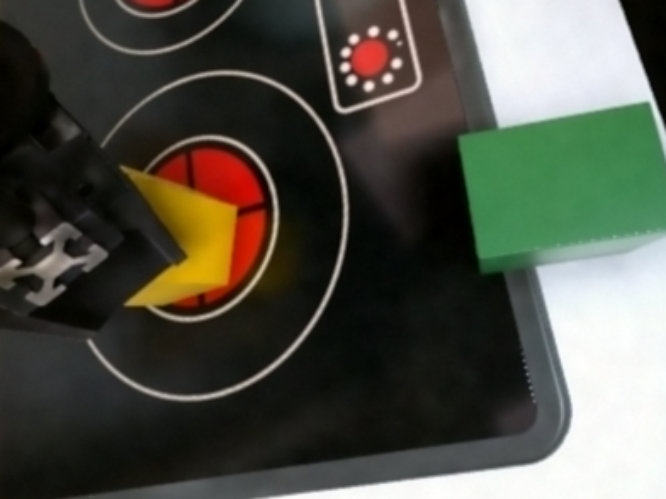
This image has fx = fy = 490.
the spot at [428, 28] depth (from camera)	140 mm
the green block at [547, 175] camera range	89 mm
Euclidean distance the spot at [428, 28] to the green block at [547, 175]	75 mm
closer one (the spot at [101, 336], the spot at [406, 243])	the spot at [406, 243]
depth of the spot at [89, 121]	193 mm
